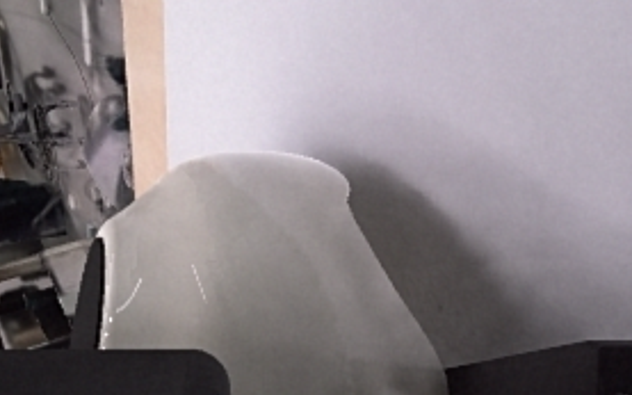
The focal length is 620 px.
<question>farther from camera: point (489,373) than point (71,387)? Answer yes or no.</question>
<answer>yes</answer>
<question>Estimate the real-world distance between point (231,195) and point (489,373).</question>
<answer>7.0 centimetres</answer>
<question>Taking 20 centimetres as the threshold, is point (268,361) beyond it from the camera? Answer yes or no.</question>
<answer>no</answer>
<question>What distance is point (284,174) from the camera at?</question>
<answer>16.3 centimetres</answer>
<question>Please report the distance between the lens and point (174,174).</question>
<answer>17.5 centimetres</answer>
